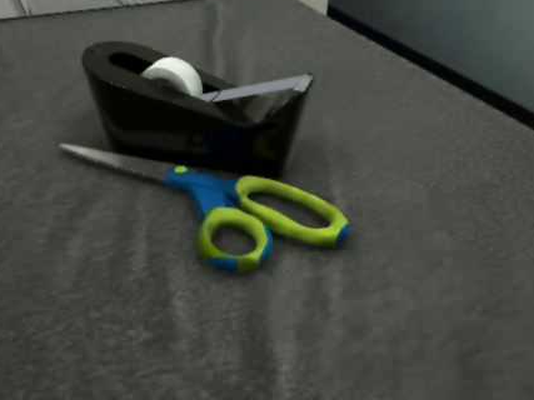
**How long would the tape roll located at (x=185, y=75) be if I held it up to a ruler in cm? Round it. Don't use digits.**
four centimetres

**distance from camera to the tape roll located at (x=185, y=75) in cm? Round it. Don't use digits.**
forty centimetres

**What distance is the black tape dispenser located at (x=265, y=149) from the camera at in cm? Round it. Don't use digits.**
thirty-eight centimetres

